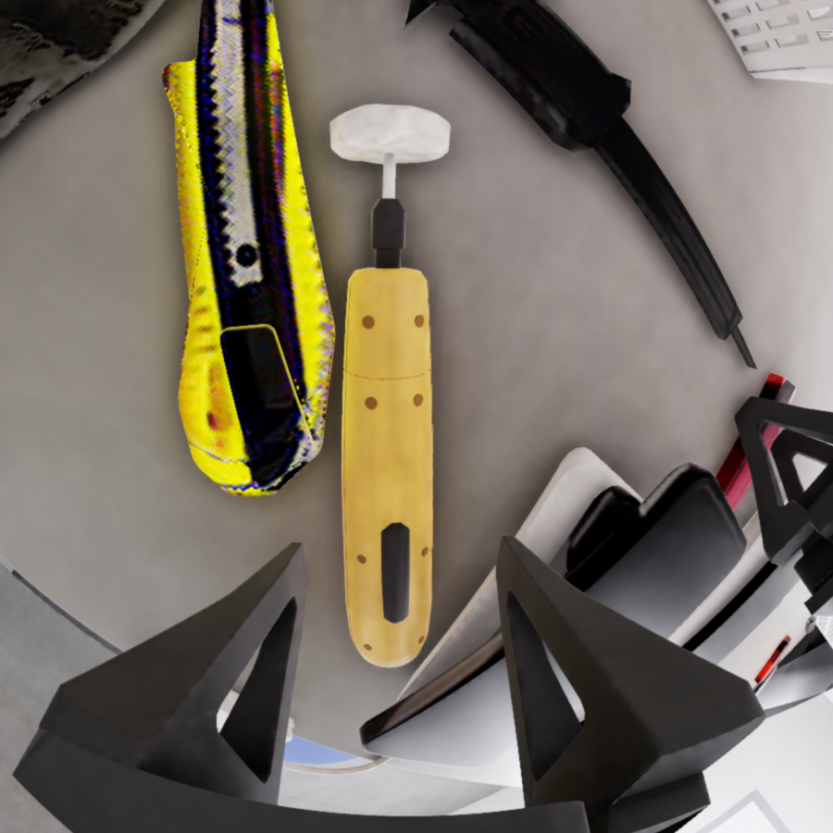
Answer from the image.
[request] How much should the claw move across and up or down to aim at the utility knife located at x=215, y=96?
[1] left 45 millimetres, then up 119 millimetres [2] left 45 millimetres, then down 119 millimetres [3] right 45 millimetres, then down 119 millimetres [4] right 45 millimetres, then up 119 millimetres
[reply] 1
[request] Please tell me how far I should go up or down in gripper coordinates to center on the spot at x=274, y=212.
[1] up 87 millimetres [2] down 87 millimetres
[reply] 1
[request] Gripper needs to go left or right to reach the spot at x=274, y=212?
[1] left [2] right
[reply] 1
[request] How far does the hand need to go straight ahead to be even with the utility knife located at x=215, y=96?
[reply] 20 millimetres
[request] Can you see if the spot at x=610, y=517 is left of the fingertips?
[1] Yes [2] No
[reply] 2
